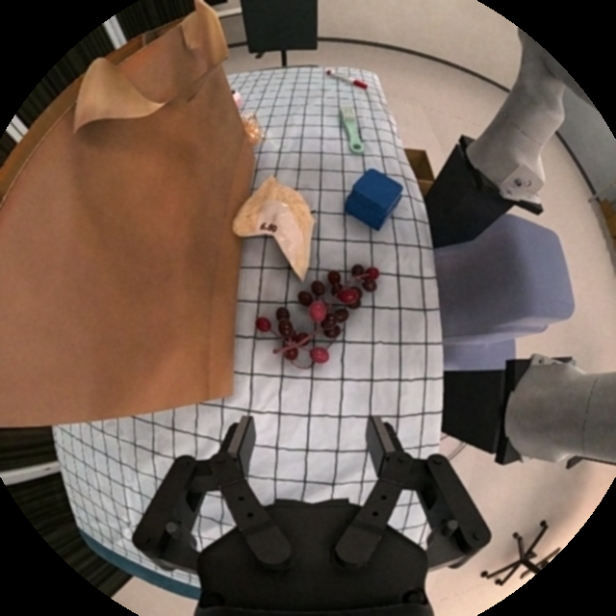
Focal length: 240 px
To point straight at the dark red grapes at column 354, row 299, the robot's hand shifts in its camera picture up.
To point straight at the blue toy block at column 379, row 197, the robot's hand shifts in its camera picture up.
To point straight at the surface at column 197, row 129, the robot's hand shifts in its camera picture up.
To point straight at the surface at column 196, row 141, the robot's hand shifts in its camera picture up.
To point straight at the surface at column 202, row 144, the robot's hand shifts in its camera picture up.
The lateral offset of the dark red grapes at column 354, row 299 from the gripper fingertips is 2.1 inches to the right.
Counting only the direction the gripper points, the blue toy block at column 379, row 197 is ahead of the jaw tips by 7.3 inches.
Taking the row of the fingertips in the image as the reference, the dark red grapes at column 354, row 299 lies above it.
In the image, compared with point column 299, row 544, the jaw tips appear higher.
